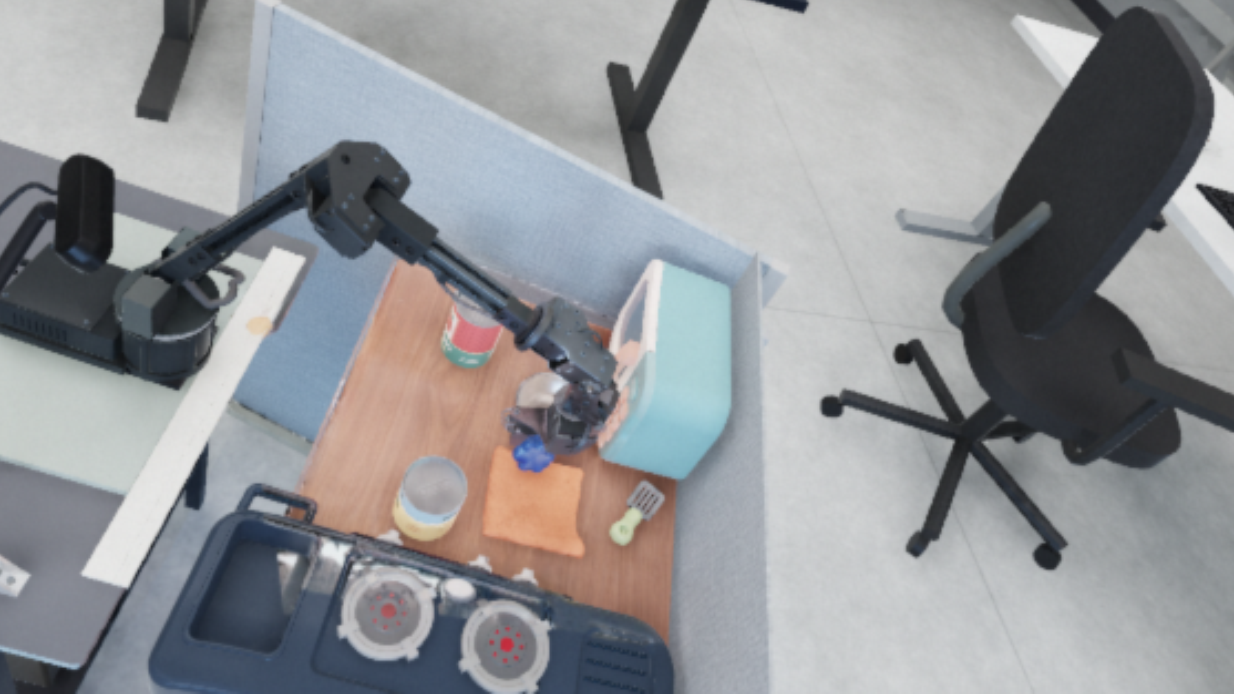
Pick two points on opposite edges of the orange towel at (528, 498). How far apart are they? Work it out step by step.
Actual size ≈ 10.0 cm
Edge pixels: (487, 489), (576, 510)
Size in the image = √((576 - 487)² + (510 - 489)²) = 91 px
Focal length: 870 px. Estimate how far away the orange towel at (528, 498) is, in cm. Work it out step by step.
Distance from the camera = focal length × actual size / size in the image = 870 × 10.0 / 91 = 95.6 cm
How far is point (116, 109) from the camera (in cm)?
207.7
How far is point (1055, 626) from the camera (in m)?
1.95
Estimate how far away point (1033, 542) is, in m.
2.10
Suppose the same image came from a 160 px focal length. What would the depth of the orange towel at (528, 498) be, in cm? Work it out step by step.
Distance from the camera = focal length × actual size / size in the image = 160 × 10.0 / 91 = 17.6 cm
